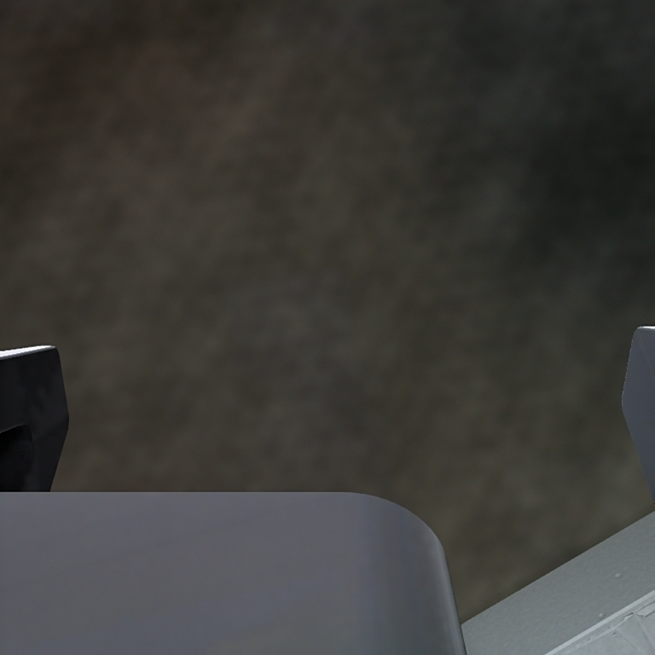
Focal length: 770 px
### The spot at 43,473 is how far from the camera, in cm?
about 11.3 centimetres

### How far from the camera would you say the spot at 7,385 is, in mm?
about 100 millimetres

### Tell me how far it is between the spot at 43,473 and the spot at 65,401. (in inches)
about 0.5 inches

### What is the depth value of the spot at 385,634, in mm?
about 32 millimetres

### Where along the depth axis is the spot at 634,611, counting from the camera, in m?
about 0.722 metres

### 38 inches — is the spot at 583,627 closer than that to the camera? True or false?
true

